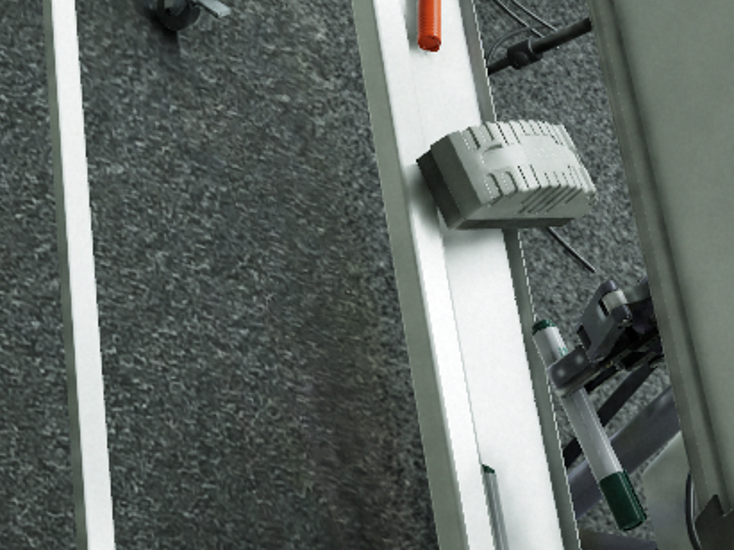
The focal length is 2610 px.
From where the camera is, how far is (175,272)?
254.8 cm

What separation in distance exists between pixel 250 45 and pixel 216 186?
22.0 centimetres

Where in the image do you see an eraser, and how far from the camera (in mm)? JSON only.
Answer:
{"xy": [492, 188], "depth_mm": 1697}

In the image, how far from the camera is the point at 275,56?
2.812 meters

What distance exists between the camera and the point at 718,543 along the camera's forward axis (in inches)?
53.77

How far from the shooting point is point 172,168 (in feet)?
8.623

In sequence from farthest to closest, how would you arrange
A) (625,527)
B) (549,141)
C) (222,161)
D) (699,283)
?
(222,161) > (549,141) > (625,527) > (699,283)

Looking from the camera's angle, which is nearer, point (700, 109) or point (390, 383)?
point (700, 109)

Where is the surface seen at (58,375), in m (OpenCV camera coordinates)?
(-0.282, 0.092, 2.394)

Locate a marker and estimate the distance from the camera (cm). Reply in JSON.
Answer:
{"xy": [597, 441], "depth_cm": 161.1}

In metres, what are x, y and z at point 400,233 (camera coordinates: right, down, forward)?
(0.022, -0.027, 1.703)

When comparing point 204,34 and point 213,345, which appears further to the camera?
point 204,34

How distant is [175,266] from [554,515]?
0.970m

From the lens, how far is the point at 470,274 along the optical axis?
1738mm

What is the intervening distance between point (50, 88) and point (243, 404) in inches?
14.94

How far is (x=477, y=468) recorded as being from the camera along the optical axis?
1596mm

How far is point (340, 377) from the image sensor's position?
8.473ft

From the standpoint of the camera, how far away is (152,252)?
2.547 m

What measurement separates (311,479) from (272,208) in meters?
0.326
